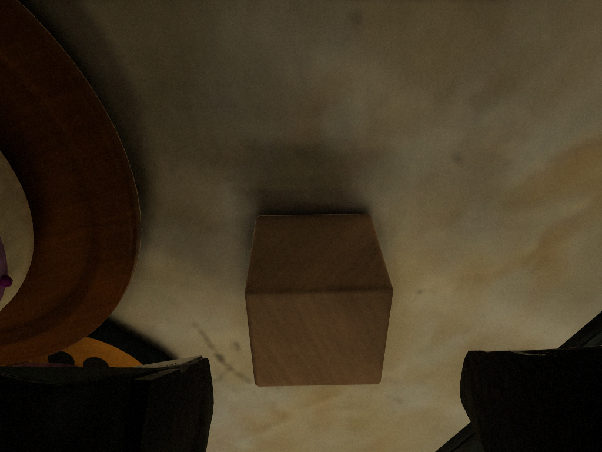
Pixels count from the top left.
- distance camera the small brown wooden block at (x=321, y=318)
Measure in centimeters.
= 8.6
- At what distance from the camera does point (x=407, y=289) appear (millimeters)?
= 122
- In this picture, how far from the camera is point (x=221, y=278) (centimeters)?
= 11.9
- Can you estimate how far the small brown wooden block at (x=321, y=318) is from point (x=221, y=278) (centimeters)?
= 4.3
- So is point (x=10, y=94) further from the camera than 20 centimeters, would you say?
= no
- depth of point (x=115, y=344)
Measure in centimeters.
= 12.7
